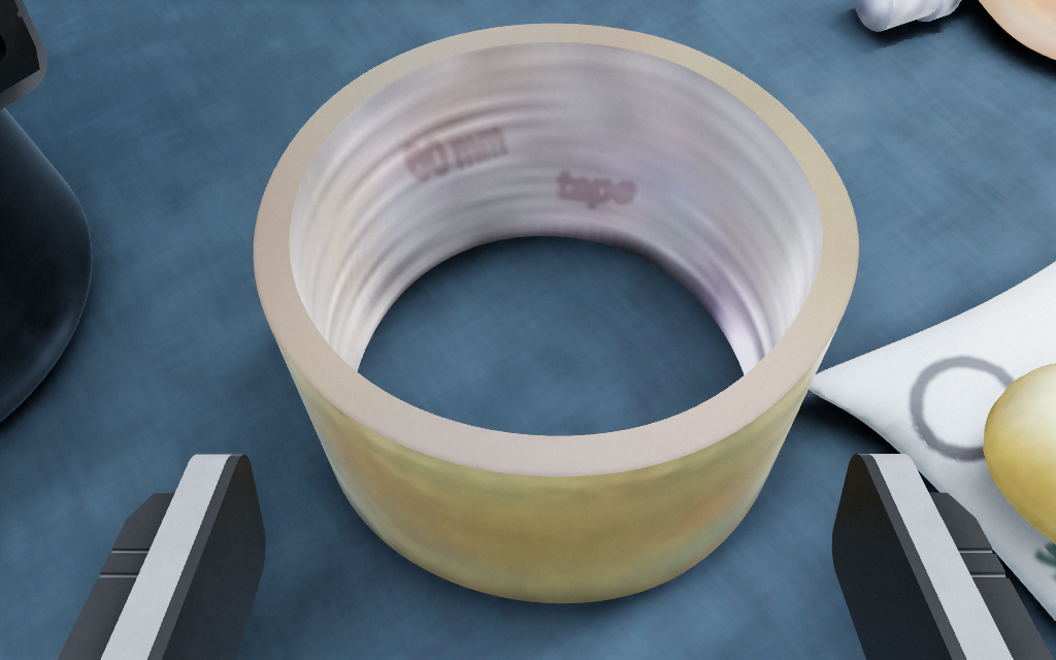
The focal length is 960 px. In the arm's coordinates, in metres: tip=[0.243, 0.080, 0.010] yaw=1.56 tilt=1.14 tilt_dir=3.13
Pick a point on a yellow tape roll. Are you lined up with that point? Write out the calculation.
Yellow tape roll: at (517, 162)
Where the gripper would land if lowered straight down: (545, 553)
Error right in the picture ≈ -0.006 m
Error up in the picture ≈ 0.071 m
Picture right, in the arm's axes = (cos(yaw), sin(yaw)) = (cos(1.56), sin(1.56)) = (0.011, 1.000)
Picture up, in the arm's axes = (-sin(yaw), cos(yaw)) = (-1.000, 0.011)
Move = error right × picture right + error up × picture up = -0.006 × (0.011, 1.000) + 0.071 × (-1.000, 0.011) = (-0.071, -0.005) m
Target = tip + move = (0.243, 0.080) + (-0.071, -0.005) = (0.172, 0.075) m
Length of the move = √((-0.071)² + (-0.005)²) = 0.071 m
Lined up (within 0.02 m)? 0.071 ≥ 0.02, so no
